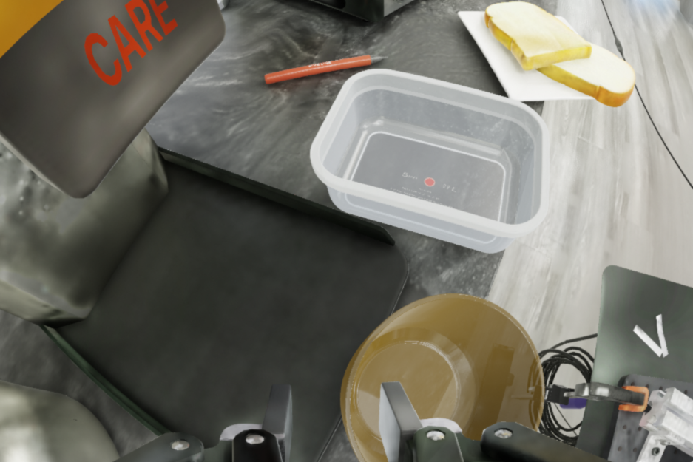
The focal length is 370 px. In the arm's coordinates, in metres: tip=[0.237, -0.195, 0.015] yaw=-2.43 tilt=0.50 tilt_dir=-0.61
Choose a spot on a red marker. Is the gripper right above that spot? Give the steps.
Red marker: at (308, 70)
Spot straight below the gripper: (342, 407)
Offset right in the image: about -0.030 m
Offset up in the image: about 0.347 m
Image right, in the arm's axes = (cos(yaw), sin(yaw)) = (cos(-2.43), sin(-2.43)) = (-0.757, -0.653)
Image up, in the arm's axes = (-sin(yaw), cos(yaw)) = (0.653, -0.757)
Move = offset right * image right + offset up * image up = -0.030 * (-0.757, -0.653) + 0.347 * (0.653, -0.757) = (0.249, -0.243) m
Target = tip + move = (0.237, -0.195) + (0.249, -0.243) = (0.486, -0.438) m
Length of the move = sqrt(0.249^2 + (-0.243)^2) = 0.348 m
Lined up (within 0.02 m)? 0.348 >= 0.02, so no
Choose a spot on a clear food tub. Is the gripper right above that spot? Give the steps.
Clear food tub: at (426, 141)
Spot straight below the gripper: (342, 407)
Offset right in the image: about 0.084 m
Offset up in the image: about 0.231 m
Image right, in the arm's axes = (cos(yaw), sin(yaw)) = (cos(-2.43), sin(-2.43)) = (-0.757, -0.653)
Image up, in the arm's axes = (-sin(yaw), cos(yaw)) = (0.653, -0.757)
Move = offset right * image right + offset up * image up = 0.084 * (-0.757, -0.653) + 0.231 * (0.653, -0.757) = (0.087, -0.230) m
Target = tip + move = (0.237, -0.195) + (0.087, -0.230) = (0.324, -0.425) m
Length of the move = sqrt(0.087^2 + (-0.230)^2) = 0.246 m
Lined up (within 0.02 m)? 0.246 >= 0.02, so no
